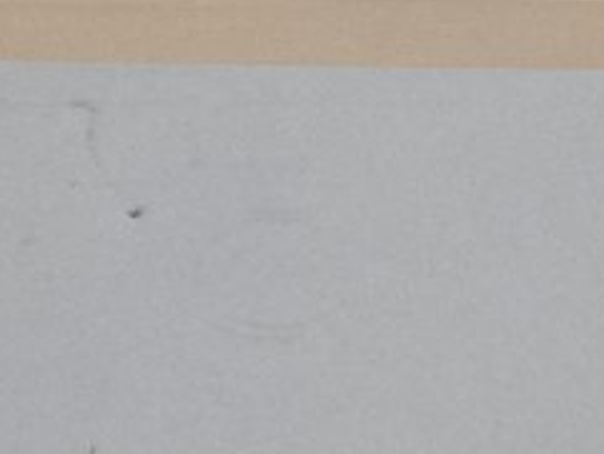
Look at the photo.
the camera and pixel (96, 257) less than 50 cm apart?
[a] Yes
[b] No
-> [a] Yes
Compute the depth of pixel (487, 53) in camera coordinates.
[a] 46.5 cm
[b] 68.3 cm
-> [a] 46.5 cm
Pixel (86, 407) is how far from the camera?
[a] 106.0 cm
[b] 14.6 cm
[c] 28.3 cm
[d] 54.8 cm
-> [c] 28.3 cm
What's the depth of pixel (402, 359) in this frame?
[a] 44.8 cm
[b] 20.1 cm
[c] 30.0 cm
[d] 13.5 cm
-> [c] 30.0 cm
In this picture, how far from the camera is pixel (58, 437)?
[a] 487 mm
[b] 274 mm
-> [b] 274 mm
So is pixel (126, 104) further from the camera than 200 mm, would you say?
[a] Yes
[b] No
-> [a] Yes
